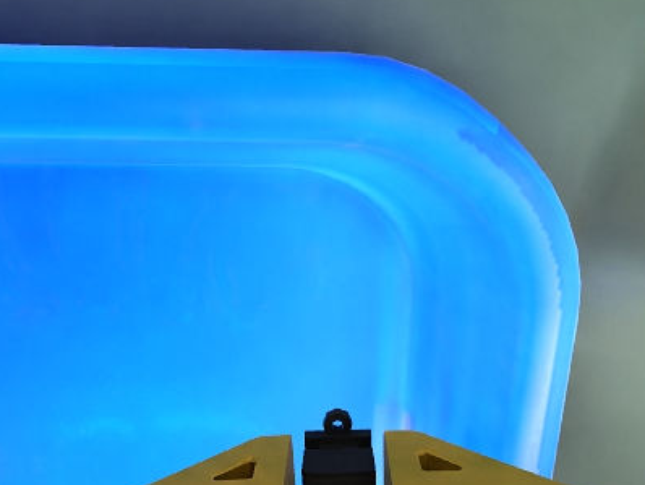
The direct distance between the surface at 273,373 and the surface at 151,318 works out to 31 mm.
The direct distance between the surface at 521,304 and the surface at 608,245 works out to 52 mm.
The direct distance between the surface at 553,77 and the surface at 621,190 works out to 31 mm.
